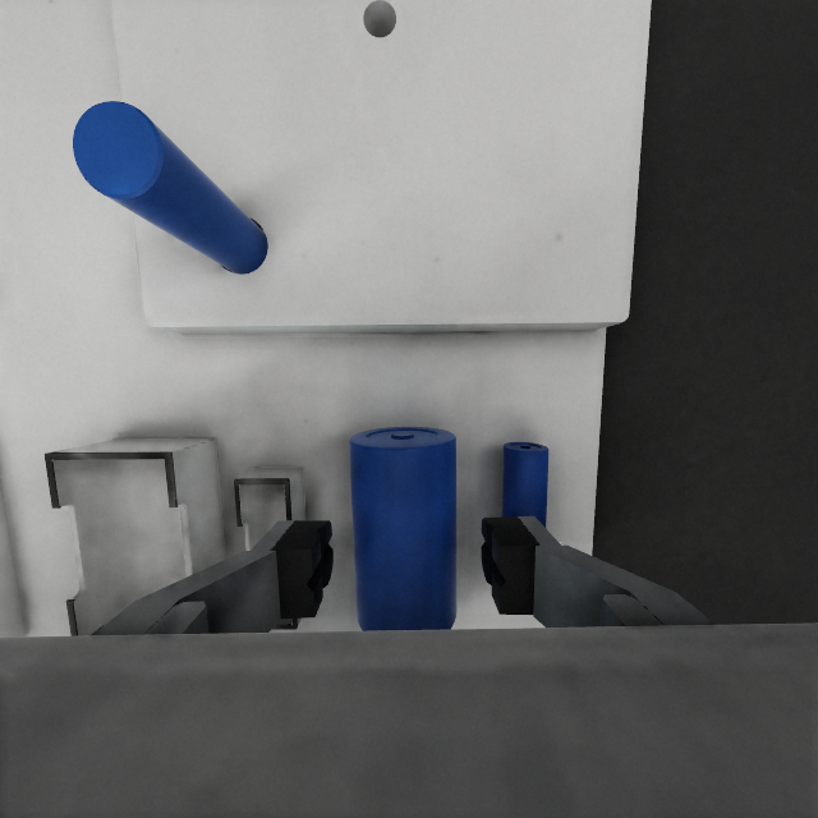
Give the sideways, vertical and forward/back distances from the fingertips to the spot at 630,72. Roughly is fine.

2 inches to the right, 5 inches up, 0 inches forward.

What move in the plane at right angles to the fingers makes the tool tip face the spot at 655,148 head-on? Roughly is fine.

3 inches to the right, 5 inches up.

What is the Euclidean distance from the gripper fingertips to the spot at 367,394? Roughly is fine.

Approximately 2 inches.

Measured only along the gripper's pointing direction, how far away from the fingertips is the spot at 655,148? Roughly is fine.

Approximately 1 inch.

